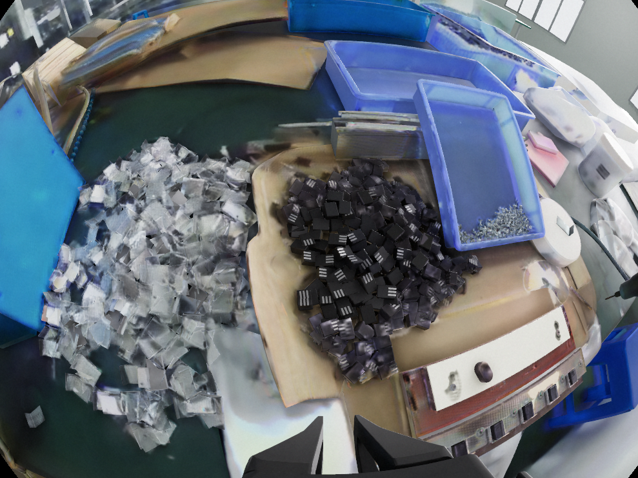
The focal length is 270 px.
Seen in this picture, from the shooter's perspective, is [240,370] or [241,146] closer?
[240,370]

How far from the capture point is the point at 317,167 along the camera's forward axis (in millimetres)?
324

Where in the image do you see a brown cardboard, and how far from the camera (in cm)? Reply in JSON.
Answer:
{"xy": [173, 61], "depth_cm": 49.5}

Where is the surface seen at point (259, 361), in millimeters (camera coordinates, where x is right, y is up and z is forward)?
(-53, -108, 217)

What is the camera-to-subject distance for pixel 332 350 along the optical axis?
0.699ft

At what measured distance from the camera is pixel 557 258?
0.263 m

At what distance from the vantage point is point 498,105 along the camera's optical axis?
0.303 metres

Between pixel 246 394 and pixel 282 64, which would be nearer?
pixel 246 394

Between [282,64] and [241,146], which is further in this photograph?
[282,64]

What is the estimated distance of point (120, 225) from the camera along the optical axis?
256 mm

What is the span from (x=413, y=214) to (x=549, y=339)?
8.71 inches

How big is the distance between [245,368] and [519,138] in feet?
1.422

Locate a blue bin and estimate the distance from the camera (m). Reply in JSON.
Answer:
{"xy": [468, 130], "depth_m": 0.306}

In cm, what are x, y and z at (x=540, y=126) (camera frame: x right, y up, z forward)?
(56.0, 28.5, 47.3)

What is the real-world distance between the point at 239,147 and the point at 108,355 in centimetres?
30.6

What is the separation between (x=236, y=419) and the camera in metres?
0.189

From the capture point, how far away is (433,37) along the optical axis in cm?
61.6

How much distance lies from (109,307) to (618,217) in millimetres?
894

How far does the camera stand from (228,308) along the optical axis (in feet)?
0.755
